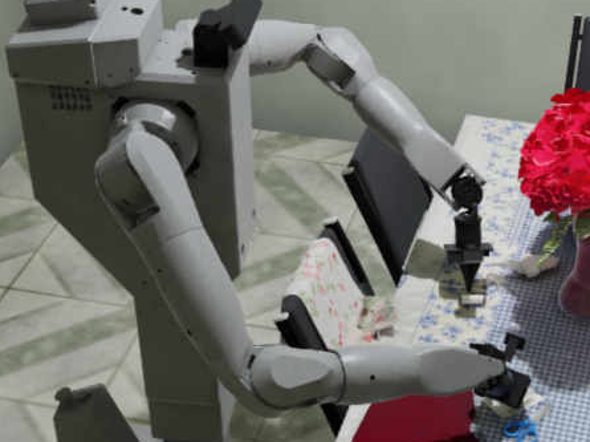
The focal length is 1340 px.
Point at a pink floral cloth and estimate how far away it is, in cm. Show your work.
Position in the image: (333, 311)
Edges: (298, 267), (373, 334)
Span in pixels = √((373 − 298)² + (334 − 267)²) = 101 px
Actual span ≈ 21.6 cm
Distance from the camera = focal length × actual span / span in pixels = 1340 × 21.6 / 101 = 286.6 cm
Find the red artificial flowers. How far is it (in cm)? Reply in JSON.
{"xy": [581, 145], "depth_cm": 269.1}
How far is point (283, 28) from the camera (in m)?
2.80
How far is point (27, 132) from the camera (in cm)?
240.7
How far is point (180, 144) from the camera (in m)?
2.33
